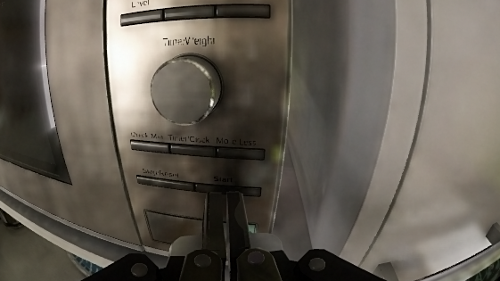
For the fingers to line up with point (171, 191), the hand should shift 3.0cm to the left.
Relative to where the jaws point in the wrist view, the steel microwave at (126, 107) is 4.7cm up.
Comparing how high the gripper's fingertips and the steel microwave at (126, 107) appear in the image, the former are lower.
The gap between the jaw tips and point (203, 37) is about 7.9cm.
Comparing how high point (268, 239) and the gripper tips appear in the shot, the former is lower.
